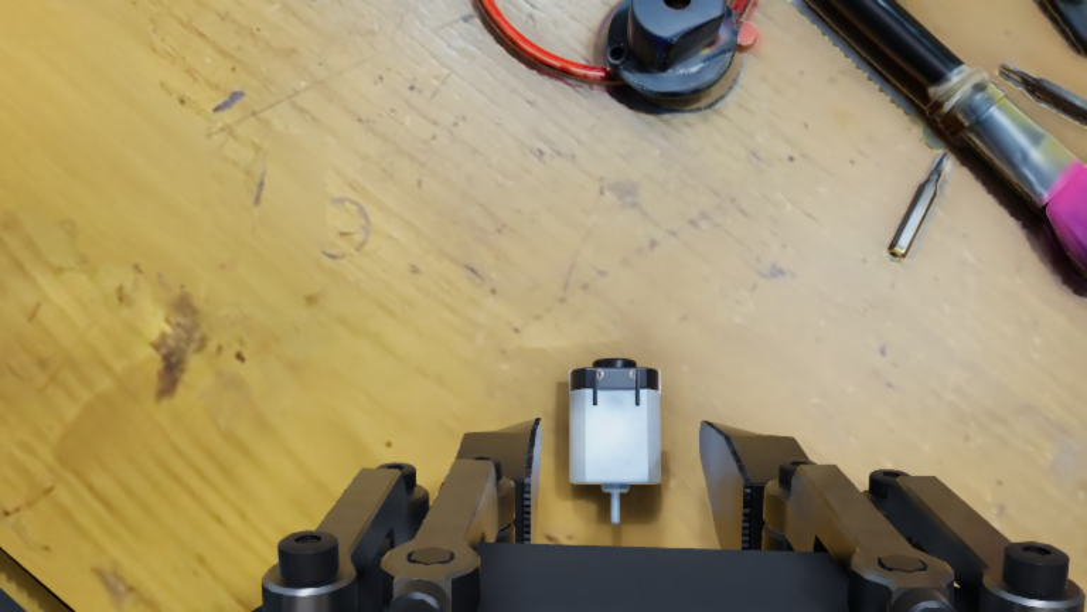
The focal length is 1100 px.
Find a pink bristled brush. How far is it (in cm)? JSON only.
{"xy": [1012, 152], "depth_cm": 24.9}
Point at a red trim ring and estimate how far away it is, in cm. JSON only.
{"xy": [607, 72], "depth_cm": 26.2}
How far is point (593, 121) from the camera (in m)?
0.265
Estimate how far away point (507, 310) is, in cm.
25.7
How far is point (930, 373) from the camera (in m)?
0.253
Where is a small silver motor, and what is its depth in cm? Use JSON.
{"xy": [629, 395], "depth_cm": 23.8}
